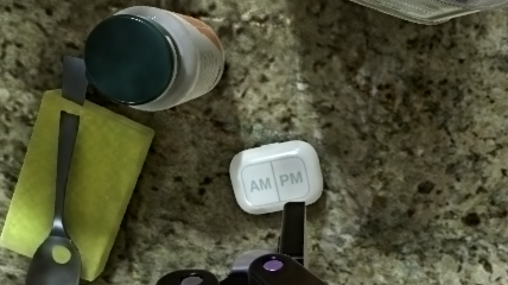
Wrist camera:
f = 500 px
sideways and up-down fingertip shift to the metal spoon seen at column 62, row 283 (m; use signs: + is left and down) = (0.21, 0.12)
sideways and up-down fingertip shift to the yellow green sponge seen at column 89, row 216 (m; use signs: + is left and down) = (0.19, 0.07)
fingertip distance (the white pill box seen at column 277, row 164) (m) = 0.16
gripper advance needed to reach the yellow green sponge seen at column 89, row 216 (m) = 0.15
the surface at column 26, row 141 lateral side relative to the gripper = left
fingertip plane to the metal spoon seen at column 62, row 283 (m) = 0.14
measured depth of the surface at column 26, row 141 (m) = 0.34
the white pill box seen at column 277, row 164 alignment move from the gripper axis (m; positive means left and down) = (0.06, 0.03)
